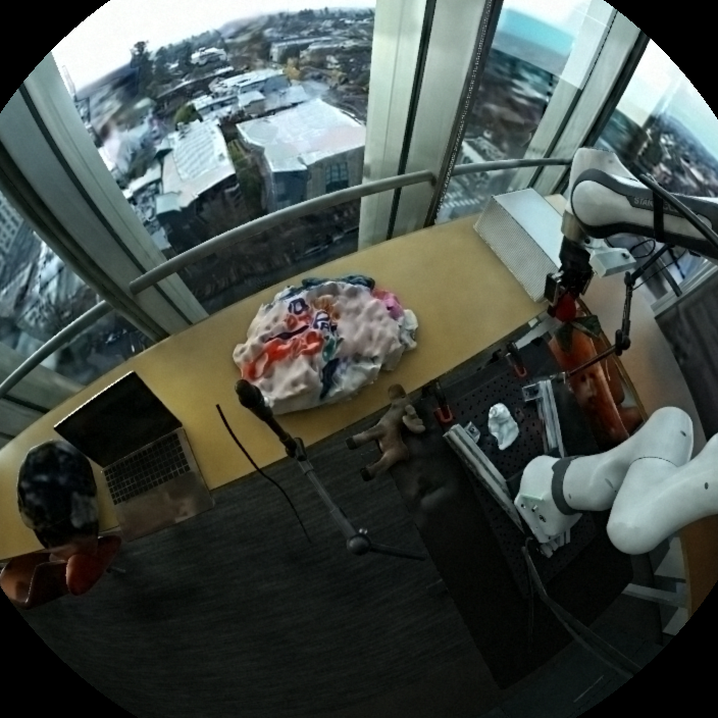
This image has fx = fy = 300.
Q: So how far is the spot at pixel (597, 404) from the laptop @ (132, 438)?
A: Straight line: 142.1 cm.
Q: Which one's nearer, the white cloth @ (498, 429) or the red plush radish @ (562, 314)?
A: The red plush radish is closer.
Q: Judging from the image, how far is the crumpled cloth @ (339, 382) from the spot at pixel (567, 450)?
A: 67.9 cm
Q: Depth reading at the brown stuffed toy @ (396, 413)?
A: About 63.8 cm.
